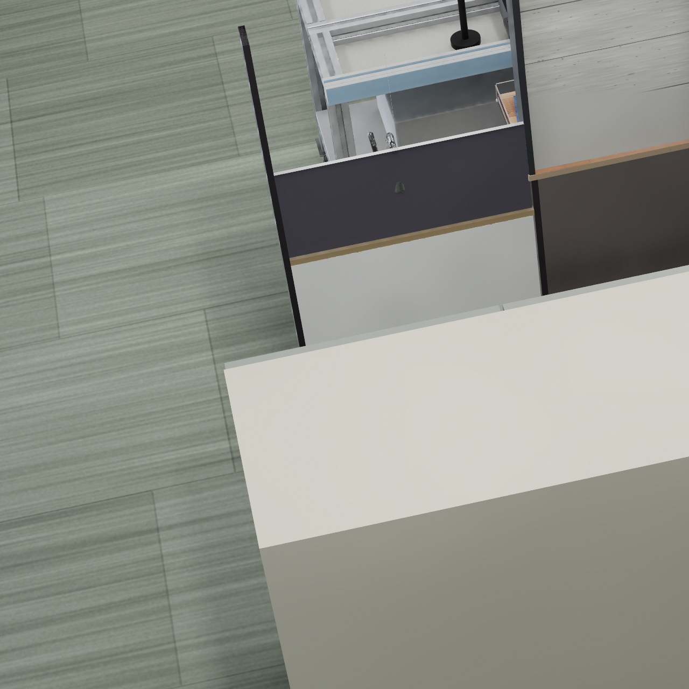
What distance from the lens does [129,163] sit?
5.24m

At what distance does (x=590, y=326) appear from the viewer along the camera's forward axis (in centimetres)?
355.7

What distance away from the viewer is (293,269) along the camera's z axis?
4.21 meters

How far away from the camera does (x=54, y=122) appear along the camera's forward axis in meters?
5.39

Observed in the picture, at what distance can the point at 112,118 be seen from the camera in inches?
211.59

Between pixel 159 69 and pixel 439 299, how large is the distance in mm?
1456

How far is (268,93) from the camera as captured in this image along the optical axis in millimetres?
5370

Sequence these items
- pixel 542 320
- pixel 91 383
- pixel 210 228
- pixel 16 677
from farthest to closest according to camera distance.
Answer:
pixel 210 228 > pixel 91 383 > pixel 16 677 > pixel 542 320

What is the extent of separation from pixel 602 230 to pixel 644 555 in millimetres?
982

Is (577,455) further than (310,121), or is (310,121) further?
(310,121)

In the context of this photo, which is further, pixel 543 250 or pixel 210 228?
pixel 210 228

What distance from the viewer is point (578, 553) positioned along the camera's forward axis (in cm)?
341.4

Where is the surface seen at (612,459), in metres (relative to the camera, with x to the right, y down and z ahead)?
(0.384, 0.166, 3.337)

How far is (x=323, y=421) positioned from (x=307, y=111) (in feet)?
6.34

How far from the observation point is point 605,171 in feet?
13.73

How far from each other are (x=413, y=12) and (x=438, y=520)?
5.190 feet

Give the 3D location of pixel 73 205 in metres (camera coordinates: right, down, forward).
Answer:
(-0.599, -0.306, 5.143)

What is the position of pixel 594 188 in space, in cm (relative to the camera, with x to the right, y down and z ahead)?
(45.2, -28.3, 420.4)

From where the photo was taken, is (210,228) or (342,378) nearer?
(342,378)

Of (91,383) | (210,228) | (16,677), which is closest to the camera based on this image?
(16,677)

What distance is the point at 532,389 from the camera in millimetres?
3469

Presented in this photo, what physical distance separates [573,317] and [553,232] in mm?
696

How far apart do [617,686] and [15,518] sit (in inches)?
52.76
